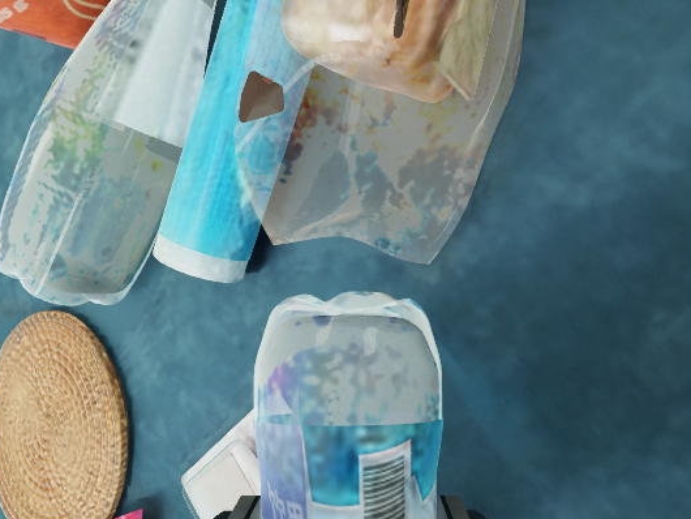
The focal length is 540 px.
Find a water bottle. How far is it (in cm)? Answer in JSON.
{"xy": [367, 423], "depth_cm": 14.7}
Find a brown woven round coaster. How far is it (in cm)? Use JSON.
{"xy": [69, 489], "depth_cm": 33.9}
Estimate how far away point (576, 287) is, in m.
0.200
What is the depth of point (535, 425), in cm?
20.6
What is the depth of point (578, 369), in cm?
19.9
